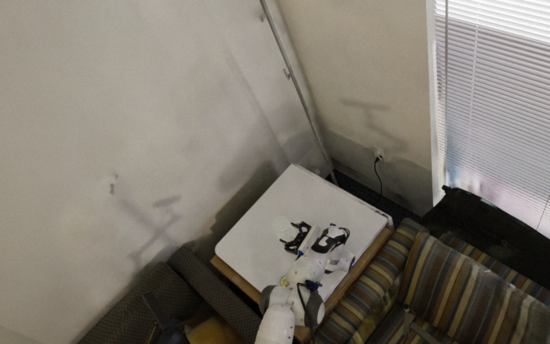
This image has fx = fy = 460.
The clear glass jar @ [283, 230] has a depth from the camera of 1.97m.
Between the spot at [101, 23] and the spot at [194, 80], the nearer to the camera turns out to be the spot at [101, 23].
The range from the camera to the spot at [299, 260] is 1.56m.
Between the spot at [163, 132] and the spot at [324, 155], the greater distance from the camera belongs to the spot at [324, 155].
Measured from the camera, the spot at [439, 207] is 2.23m away.
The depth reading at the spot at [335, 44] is 2.05m.
